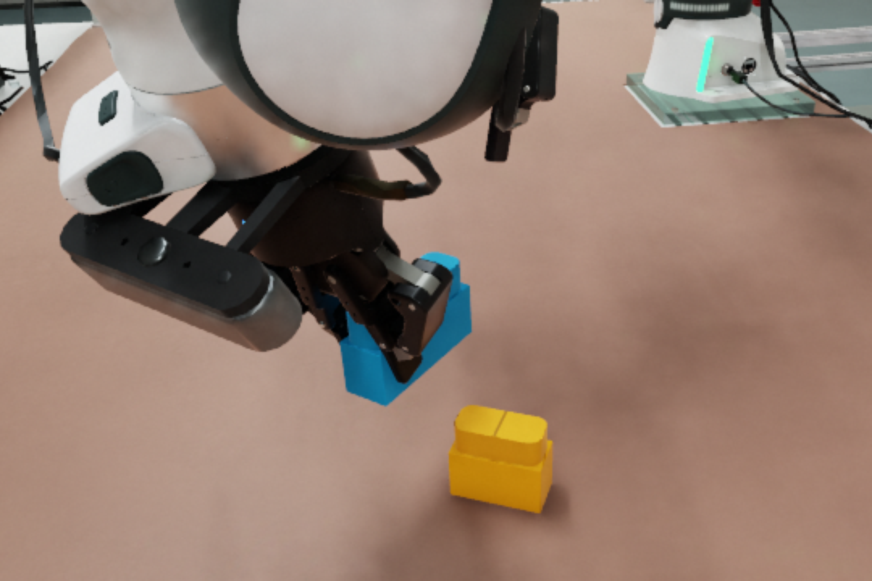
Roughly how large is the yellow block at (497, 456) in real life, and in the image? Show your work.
Real size ≈ 6.8 cm
Opposite edges: (450, 448), (552, 467)
Apparent size = sqrt((552 - 450)^2 + (467 - 448)^2) = 104 px
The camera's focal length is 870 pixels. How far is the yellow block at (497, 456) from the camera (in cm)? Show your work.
Depth = focal length * real size / apparent size = 870 * 6.8 / 104 = 56.9 cm
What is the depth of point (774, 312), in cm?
77.9
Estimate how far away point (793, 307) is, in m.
0.786
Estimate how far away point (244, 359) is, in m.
0.724
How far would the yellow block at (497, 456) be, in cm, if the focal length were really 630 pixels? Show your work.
Depth = focal length * real size / apparent size = 630 * 6.8 / 104 = 41.2 cm
